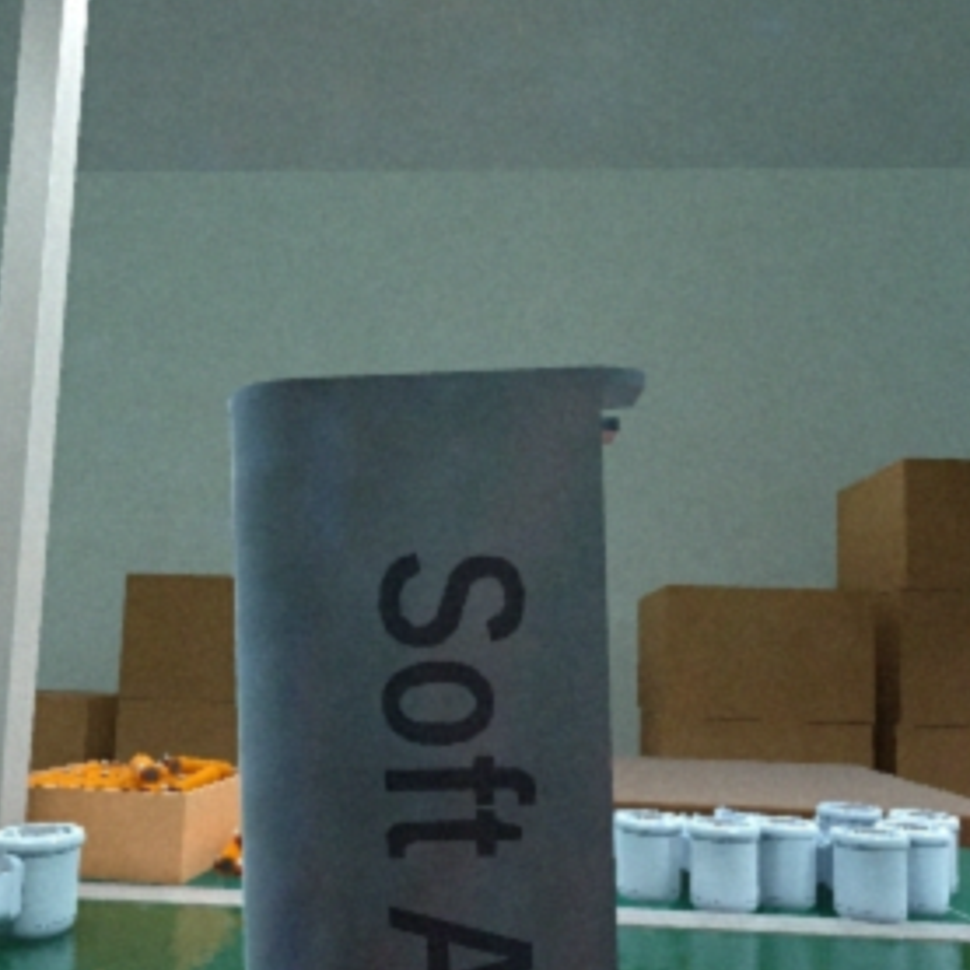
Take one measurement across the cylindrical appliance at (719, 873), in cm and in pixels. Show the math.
Actual size ~ 7.1 cm
Endpoints: (719, 819), (719, 913)
Apparent size = 913 - 819 = 94 px
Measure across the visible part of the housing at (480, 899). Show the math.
Actual size ~ 2.9 cm
Endpoints: (241, 899), (615, 899)
Apparent size = 615 - 241 = 374 px
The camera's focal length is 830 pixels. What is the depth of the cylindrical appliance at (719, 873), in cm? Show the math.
Depth = focal length * actual size / apparent size = 830 * 7.1 / 94 = 62.7 cm
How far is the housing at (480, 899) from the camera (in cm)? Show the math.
Depth = focal length * actual size / apparent size = 830 * 2.9 / 374 = 6.4 cm
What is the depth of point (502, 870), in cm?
6.2
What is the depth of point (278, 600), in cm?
6.3
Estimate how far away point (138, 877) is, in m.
0.67
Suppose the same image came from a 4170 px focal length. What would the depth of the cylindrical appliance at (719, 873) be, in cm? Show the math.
Depth = focal length * actual size / apparent size = 4170 * 7.1 / 94 = 315.0 cm
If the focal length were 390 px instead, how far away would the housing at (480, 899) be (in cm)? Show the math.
Depth = focal length * actual size / apparent size = 390 * 2.9 / 374 = 3.0 cm
